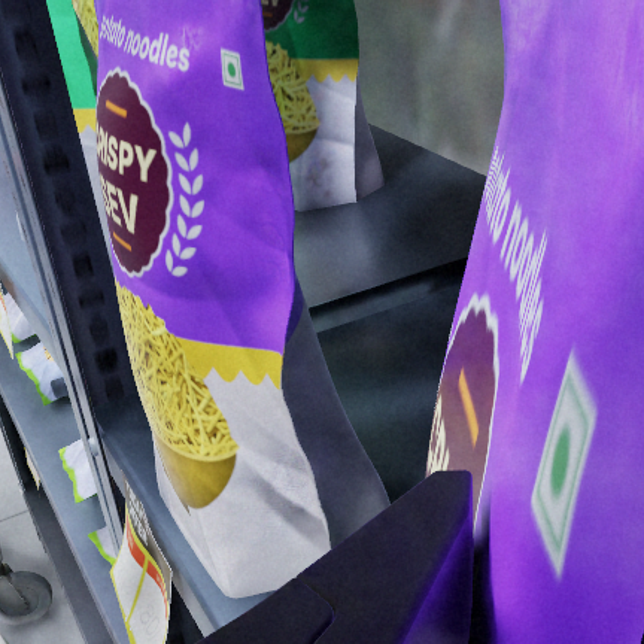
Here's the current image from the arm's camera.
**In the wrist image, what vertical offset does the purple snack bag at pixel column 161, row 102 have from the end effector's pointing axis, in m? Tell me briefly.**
Shift 0.024 m up to line up.

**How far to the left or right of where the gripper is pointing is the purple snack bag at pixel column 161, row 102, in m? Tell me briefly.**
Something like 0.131 m left.

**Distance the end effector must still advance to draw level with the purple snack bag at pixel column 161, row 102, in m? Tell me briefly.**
0.273 m ahead.

